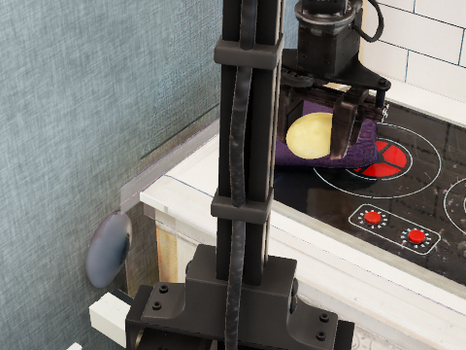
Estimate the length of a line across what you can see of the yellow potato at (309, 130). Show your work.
Real size ≈ 3.4 cm
Edges: (309, 113), (309, 158)
Size in pixels = 158 − 113 = 45 px
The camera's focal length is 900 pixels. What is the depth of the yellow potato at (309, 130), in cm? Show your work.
Depth = focal length × real size ÷ size in pixels = 900 × 3.4 ÷ 45 = 68.0 cm
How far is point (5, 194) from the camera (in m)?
0.743
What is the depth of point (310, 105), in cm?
79.6
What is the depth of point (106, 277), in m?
0.864
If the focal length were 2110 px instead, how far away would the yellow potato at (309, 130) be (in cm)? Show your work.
Depth = focal length × real size ÷ size in pixels = 2110 × 3.4 ÷ 45 = 159.4 cm
